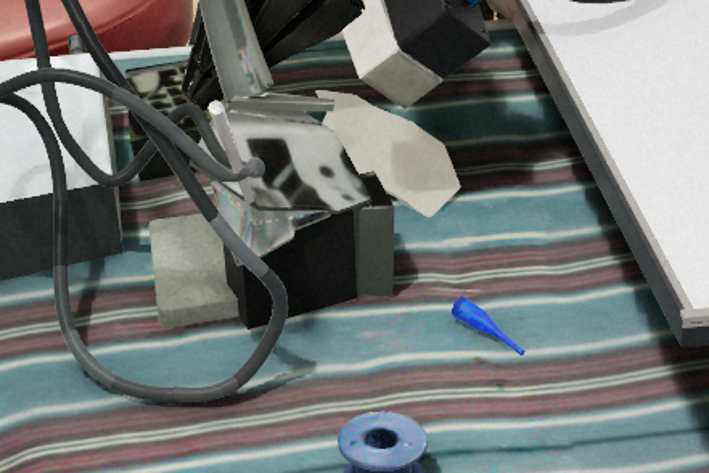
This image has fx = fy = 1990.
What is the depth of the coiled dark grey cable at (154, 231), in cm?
71.4
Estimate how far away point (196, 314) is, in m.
0.752
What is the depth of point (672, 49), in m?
0.784
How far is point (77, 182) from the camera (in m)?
0.765
